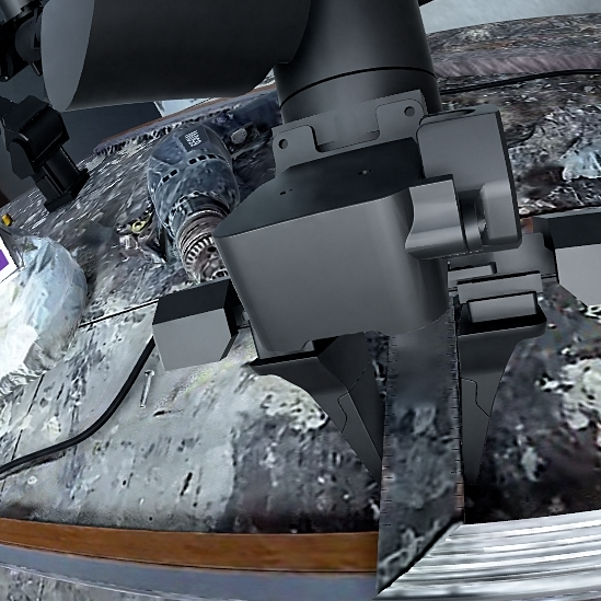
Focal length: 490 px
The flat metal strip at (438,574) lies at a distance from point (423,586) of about 0.7 centimetres.
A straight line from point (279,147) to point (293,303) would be 6.6 centimetres long.
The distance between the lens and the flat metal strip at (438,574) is 13.8 centimetres.
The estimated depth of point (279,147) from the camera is 15.1 centimetres.
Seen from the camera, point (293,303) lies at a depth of 10.7 centimetres.
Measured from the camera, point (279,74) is 15.9 centimetres away.
